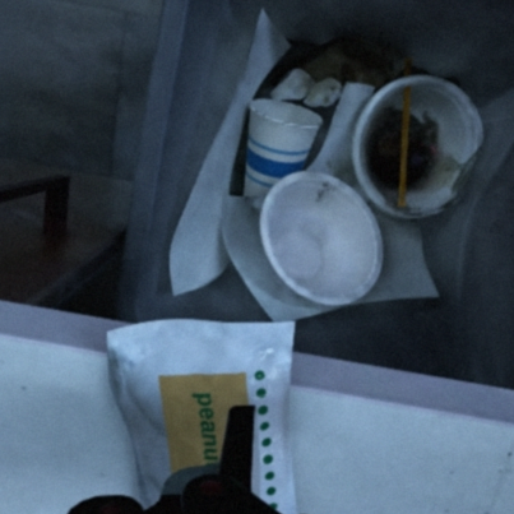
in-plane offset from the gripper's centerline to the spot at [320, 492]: Left 0.014 m / down 0.060 m.
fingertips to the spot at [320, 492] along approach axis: 0.055 m.
